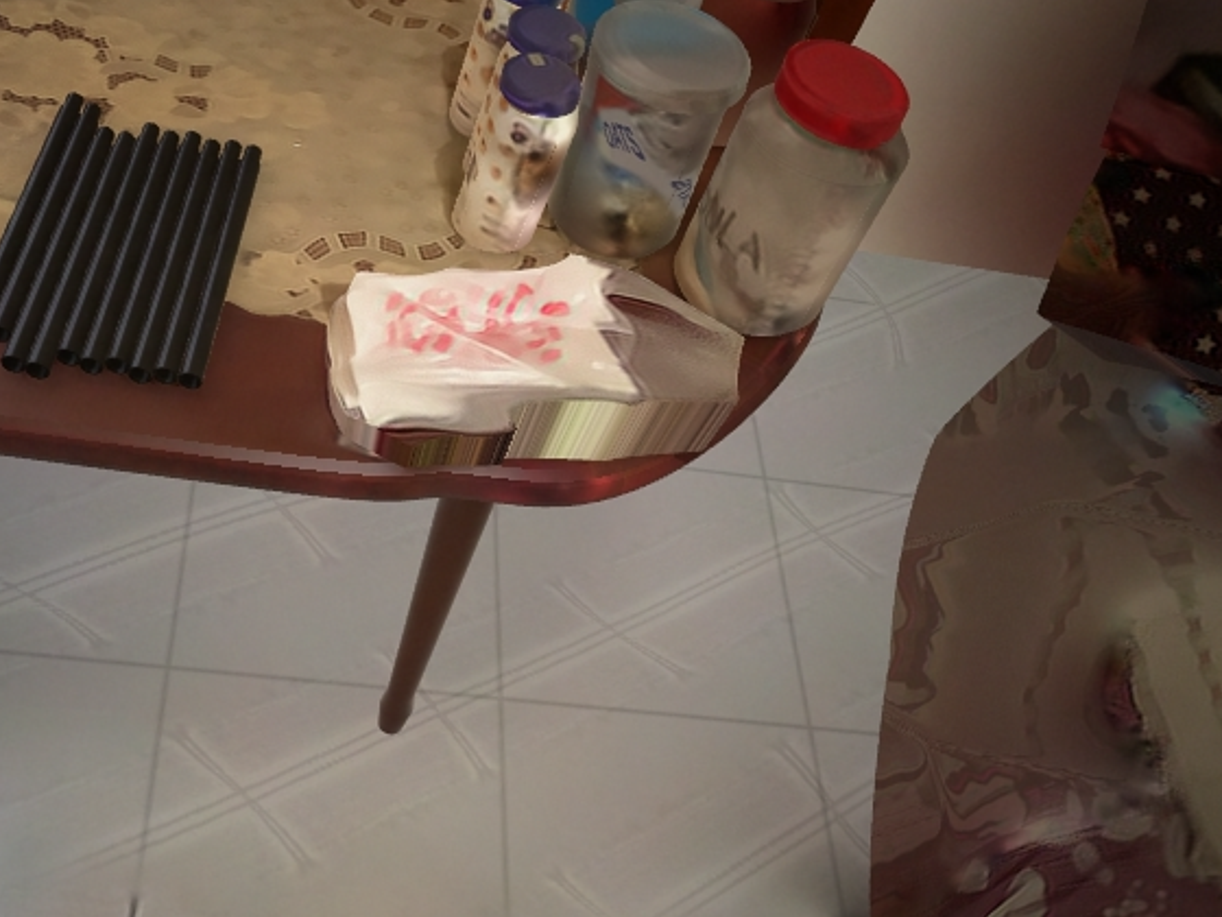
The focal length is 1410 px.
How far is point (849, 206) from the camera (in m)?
0.995
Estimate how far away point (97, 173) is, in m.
1.048
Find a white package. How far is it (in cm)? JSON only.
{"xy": [540, 385], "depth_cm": 93.3}
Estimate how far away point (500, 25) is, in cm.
109.9
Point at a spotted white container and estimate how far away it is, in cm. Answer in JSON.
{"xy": [518, 175], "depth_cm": 104.1}
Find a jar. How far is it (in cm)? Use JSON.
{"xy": [773, 239], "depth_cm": 102.1}
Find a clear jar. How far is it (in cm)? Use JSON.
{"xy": [601, 180], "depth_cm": 106.5}
